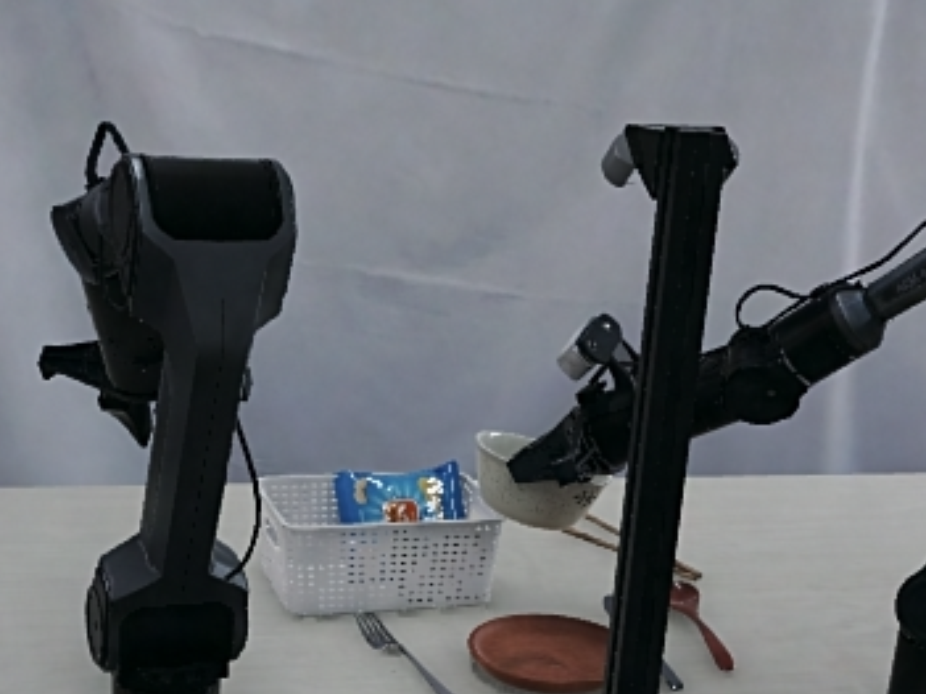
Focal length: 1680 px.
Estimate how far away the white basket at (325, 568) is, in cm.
159.5
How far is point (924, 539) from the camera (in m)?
1.900
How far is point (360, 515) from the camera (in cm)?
163.4
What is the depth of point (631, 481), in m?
1.083
